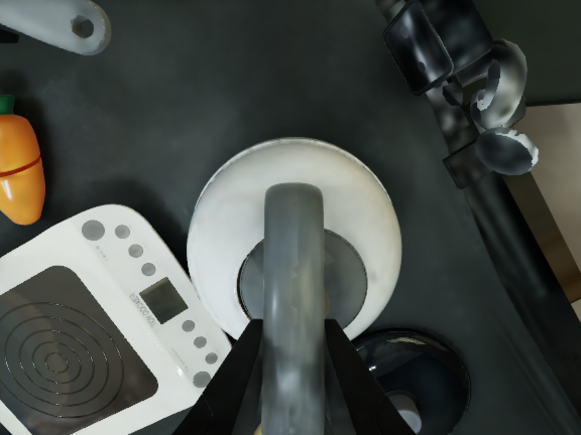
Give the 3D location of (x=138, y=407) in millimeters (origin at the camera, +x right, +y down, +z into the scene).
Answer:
(-109, 137, 263)

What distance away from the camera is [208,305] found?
0.184 m

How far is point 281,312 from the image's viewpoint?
0.113 m

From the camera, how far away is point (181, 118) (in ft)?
0.781

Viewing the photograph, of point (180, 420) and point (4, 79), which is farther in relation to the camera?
point (180, 420)

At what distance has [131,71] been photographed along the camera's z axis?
231 mm

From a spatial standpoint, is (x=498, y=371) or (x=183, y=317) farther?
(x=498, y=371)

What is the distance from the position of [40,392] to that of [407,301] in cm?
27.2

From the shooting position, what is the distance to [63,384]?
260mm

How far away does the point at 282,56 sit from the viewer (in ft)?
0.738

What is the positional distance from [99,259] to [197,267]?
0.093m

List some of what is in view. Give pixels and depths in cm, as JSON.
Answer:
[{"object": "toy kettle", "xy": [300, 203], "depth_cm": 12.7}]

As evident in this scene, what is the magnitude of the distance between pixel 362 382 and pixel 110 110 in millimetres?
228

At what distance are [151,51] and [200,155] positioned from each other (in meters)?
0.069

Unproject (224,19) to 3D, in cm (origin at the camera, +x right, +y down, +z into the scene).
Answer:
(-4.0, -12.0, 22.1)

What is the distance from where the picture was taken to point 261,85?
23.0cm

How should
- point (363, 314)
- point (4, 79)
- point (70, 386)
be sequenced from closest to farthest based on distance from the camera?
point (363, 314), point (4, 79), point (70, 386)

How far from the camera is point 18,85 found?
9.32 inches
